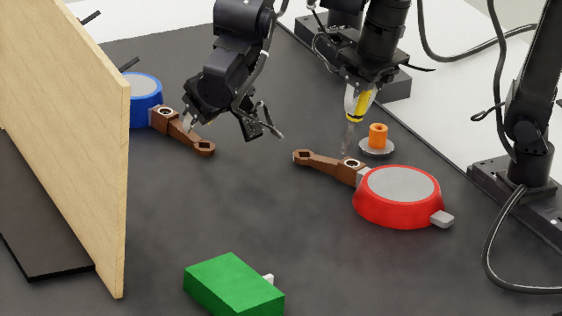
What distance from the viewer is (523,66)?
2808 mm

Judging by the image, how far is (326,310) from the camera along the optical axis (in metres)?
2.65

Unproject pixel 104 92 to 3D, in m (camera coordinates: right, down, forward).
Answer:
(-0.231, -0.086, 2.538)

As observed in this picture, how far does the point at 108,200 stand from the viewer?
2596 millimetres

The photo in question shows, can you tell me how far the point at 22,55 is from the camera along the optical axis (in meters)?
2.85

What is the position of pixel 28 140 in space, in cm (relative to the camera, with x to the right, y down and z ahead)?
(-37.7, -2.6, 289.1)

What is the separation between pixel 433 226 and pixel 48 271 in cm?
58.1

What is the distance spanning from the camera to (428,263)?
2.77m

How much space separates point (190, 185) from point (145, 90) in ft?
0.72

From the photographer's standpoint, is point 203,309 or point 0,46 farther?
point 0,46

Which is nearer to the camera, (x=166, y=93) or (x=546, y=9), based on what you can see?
(x=546, y=9)

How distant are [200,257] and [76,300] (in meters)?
0.21

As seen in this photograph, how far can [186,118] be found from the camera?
2.95 meters

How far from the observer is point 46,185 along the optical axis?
2841mm

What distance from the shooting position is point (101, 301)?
103.71 inches

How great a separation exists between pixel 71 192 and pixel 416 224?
510mm

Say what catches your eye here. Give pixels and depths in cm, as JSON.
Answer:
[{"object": "frying pan", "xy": [417, 204], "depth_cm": 284.5}, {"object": "screwdriver", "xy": [359, 118], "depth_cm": 288.1}, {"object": "chest", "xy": [256, 296], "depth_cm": 260.8}, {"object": "holder", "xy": [378, 142], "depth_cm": 302.6}, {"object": "handle", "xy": [196, 142], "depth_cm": 300.1}]

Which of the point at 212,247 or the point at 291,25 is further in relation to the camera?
the point at 291,25
